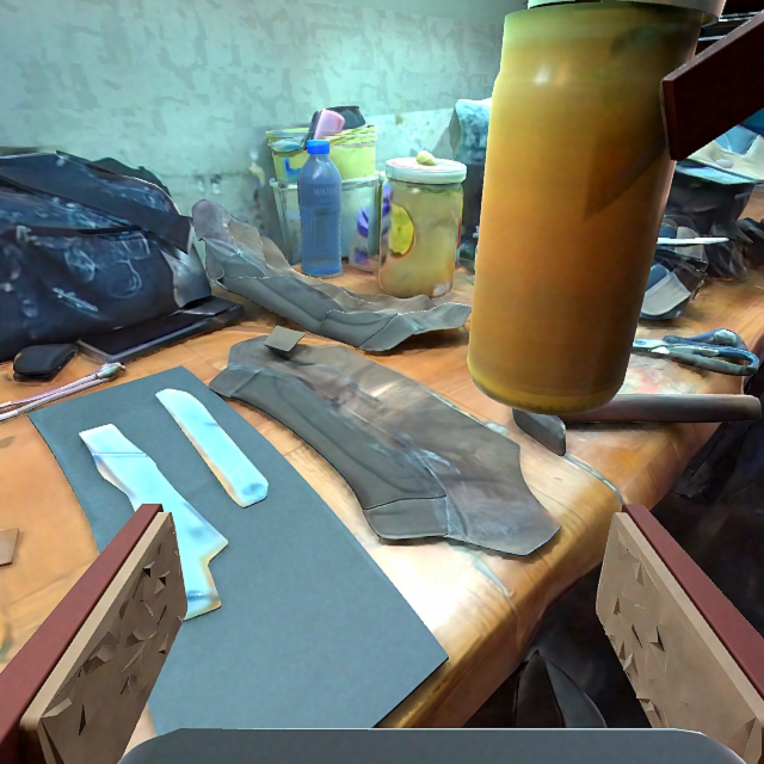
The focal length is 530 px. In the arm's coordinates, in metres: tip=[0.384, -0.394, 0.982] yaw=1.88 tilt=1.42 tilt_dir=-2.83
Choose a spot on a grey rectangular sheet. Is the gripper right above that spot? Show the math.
Grey rectangular sheet: pixel (346, 663)
Where the gripper would land: below the picture
Offset right in the picture ≈ -0.016 m
Offset up in the picture ≈ 0.094 m
Picture right, in the arm's axes = (cos(yaw), sin(yaw)) = (cos(1.88), sin(1.88)) = (-0.304, 0.953)
Picture up, in the arm's axes = (-sin(yaw), cos(yaw)) = (-0.953, -0.304)
Move = offset right × picture right + offset up × picture up = -0.016 × (-0.304, 0.953) + 0.094 × (-0.953, -0.304) = (-0.085, -0.044) m
Goal = tip + move = (0.384, -0.394) + (-0.085, -0.044) = (0.299, -0.438) m
Distance to move = √((-0.085)² + (-0.044)²) = 0.096 m
Lined up (within 0.02 m)? 0.096 ≥ 0.02, so no
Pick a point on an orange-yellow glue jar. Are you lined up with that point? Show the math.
Orange-yellow glue jar: pixel (547, 147)
Where the gripper would land: below the picture
Offset right in the picture ≈ 0.047 m
Offset up in the picture ≈ 0.107 m
Picture right, in the arm's axes = (cos(yaw), sin(yaw)) = (cos(1.88), sin(1.88)) = (-0.304, 0.953)
Picture up, in the arm's axes = (-sin(yaw), cos(yaw)) = (-0.953, -0.304)
Move = offset right × picture right + offset up × picture up = 0.047 × (-0.304, 0.953) + 0.107 × (-0.953, -0.304) = (-0.116, 0.012) m
Goal = tip + move = (0.384, -0.394) + (-0.116, 0.012) = (0.268, -0.382) m
Distance to move = √((-0.116)² + 0.012²) = 0.117 m
Lined up (within 0.02 m)? 0.117 ≥ 0.02, so no
